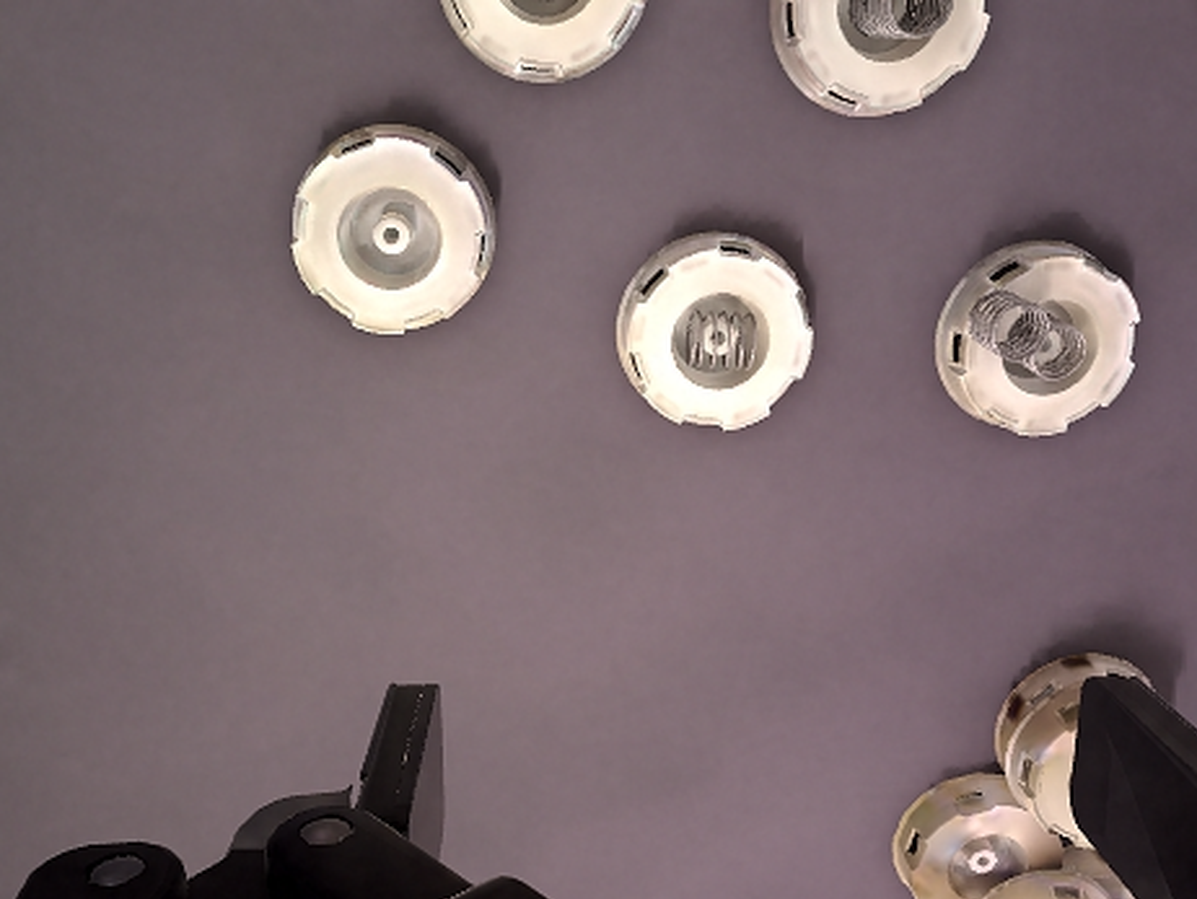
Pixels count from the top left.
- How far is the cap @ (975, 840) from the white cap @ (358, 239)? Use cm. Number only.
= 33.5
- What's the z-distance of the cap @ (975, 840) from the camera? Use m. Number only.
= 0.475
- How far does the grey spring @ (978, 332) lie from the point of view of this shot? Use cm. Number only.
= 38.0
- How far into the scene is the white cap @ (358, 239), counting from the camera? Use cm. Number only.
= 38.0
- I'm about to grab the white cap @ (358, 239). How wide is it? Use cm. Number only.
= 6.2
